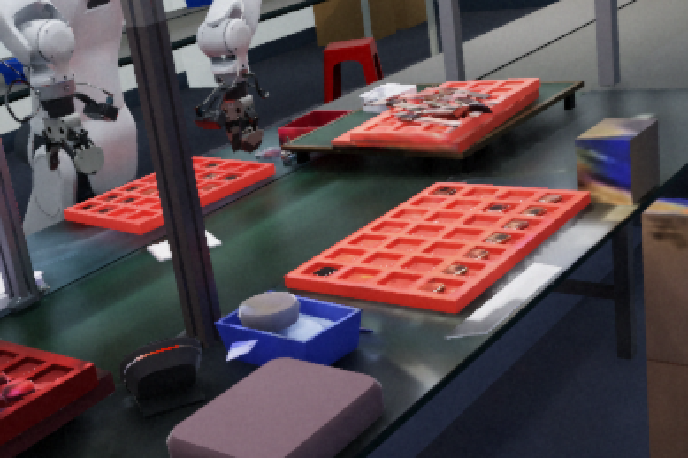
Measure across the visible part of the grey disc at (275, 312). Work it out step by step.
True span ≈ 8.0 cm
Edges: (238, 312), (298, 312)
Span in the image = 298 - 238 = 60 px
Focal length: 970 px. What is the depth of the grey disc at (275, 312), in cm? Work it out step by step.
Distance from the camera = focal length * true span / span in the image = 970 * 8.0 / 60 = 129.3 cm
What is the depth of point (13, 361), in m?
1.199
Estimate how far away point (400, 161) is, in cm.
211.4
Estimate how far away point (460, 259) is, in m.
1.476
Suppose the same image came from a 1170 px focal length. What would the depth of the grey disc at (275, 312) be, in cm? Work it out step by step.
Distance from the camera = focal length * true span / span in the image = 1170 * 8.0 / 60 = 156.0 cm
